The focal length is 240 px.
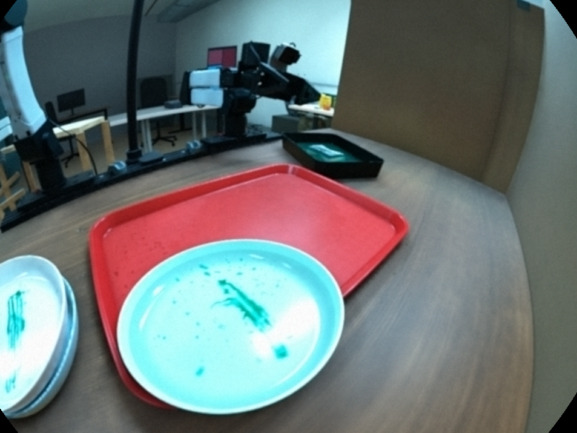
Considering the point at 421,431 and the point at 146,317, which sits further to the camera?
the point at 146,317

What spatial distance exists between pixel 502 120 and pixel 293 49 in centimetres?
71.8

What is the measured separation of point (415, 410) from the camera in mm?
125

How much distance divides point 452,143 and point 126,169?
0.994m

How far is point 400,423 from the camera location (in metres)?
0.118

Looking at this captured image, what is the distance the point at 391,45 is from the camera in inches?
26.57

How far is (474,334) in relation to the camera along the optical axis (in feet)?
0.596

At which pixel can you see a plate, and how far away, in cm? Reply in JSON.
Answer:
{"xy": [277, 297], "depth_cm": 20.1}

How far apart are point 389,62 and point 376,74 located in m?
0.077

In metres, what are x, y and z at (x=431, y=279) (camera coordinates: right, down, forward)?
(0.183, 0.080, 0.257)

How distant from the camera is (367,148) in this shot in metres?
0.774

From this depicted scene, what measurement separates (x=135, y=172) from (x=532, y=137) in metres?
1.086

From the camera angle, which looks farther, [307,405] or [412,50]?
[412,50]

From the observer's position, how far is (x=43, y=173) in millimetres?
275

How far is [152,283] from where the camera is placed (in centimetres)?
20.0

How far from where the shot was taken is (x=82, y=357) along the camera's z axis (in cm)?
12.7

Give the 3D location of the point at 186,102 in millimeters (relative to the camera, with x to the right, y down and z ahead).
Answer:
(-338, -380, 675)

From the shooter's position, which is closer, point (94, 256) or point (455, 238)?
point (94, 256)
